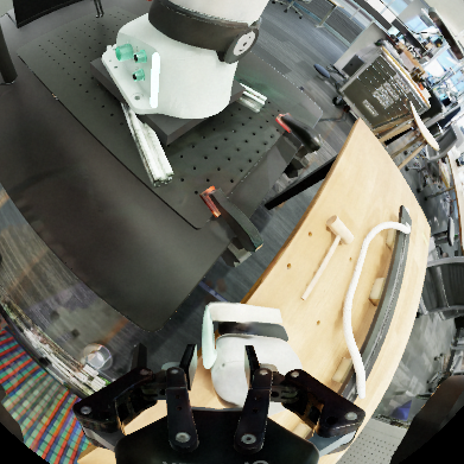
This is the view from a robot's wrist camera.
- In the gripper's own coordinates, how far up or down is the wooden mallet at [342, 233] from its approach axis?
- up 9.3 cm
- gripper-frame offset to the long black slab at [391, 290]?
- right 37.7 cm; down 4.5 cm; forward 21.9 cm
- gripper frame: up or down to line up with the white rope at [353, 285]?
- down
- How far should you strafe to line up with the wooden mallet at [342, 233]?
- right 23.8 cm
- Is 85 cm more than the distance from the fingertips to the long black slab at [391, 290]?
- yes
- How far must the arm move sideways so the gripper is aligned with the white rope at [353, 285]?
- right 27.2 cm
